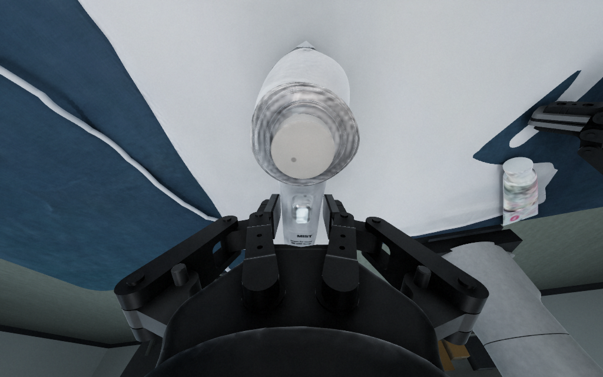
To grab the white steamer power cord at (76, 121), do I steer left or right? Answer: Left
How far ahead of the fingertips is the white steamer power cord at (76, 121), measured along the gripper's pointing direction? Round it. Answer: 6 cm
